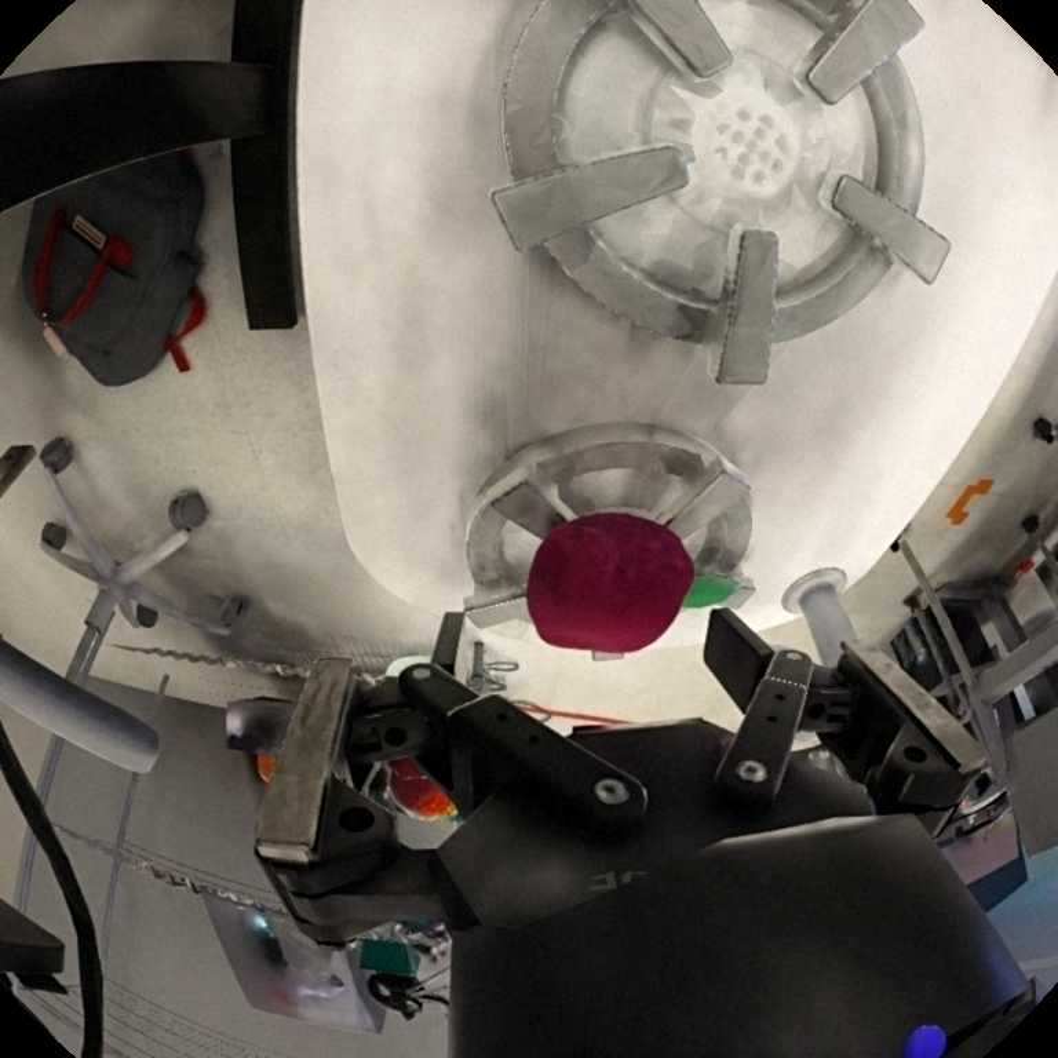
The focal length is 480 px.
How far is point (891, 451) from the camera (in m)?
0.18
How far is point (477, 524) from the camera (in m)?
0.19
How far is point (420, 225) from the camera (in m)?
0.12
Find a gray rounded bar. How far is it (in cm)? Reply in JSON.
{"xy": [66, 717], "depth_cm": 47.4}
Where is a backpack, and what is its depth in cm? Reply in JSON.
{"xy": [112, 262], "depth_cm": 38.8}
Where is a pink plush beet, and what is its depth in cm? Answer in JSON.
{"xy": [588, 572], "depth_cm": 12.5}
